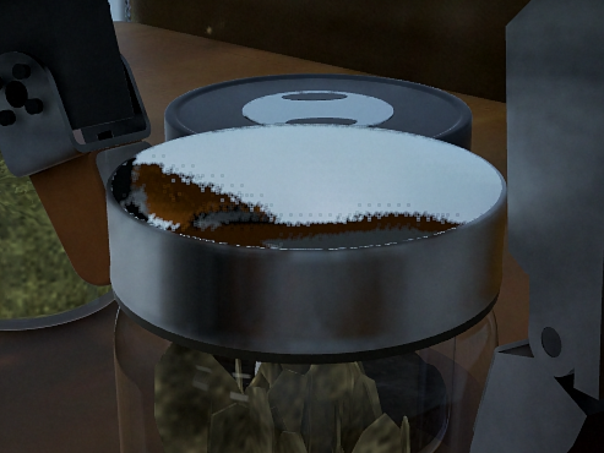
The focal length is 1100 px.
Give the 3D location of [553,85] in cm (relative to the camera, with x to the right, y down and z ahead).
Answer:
(3.8, -2.1, 16.6)

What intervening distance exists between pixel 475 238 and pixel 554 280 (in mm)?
31

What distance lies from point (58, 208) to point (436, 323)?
0.107 meters

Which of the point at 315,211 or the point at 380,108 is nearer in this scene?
the point at 315,211

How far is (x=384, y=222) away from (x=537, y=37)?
1.85 inches

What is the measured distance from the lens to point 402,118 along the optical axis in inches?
12.30

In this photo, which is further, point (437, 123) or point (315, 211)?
point (437, 123)

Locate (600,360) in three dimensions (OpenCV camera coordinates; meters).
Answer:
(0.045, 0.020, 0.167)

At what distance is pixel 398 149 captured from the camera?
239 mm

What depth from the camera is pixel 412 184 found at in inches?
8.57

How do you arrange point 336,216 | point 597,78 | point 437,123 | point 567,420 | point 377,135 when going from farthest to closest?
point 437,123, point 377,135, point 336,216, point 567,420, point 597,78

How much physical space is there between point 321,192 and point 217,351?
0.038 m

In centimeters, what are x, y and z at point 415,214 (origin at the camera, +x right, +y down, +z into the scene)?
(2.1, -0.2, 20.2)

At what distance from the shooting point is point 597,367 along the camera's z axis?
0.548 ft

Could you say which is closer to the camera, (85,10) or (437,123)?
(85,10)

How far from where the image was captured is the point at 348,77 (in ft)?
1.168

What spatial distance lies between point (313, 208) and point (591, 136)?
6.0 cm

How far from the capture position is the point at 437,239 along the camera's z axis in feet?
0.637

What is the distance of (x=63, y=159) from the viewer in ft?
0.844

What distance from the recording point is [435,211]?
0.204m

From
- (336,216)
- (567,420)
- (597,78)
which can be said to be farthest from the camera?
(336,216)

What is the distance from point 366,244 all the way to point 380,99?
5.73 inches

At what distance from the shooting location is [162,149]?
240 millimetres
